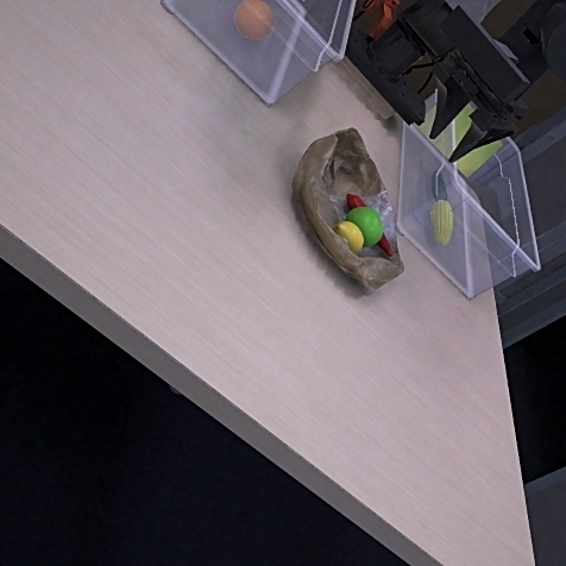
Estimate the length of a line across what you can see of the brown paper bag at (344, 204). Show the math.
Physical size ~ 17.4 cm
Endpoints: (317, 139), (380, 287)
Apparent size = sqrt((380 - 317)**2 + (287 - 139)**2) = 161 px
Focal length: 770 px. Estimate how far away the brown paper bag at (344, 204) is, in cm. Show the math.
Distance from the camera = focal length * physical size / apparent size = 770 * 17.4 / 161 = 83.2 cm
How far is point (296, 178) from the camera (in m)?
0.800
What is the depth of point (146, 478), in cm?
139.4
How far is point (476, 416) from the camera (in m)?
0.880
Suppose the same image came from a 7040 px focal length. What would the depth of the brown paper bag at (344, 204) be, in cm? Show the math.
Distance from the camera = focal length * physical size / apparent size = 7040 * 17.4 / 161 = 760.8 cm
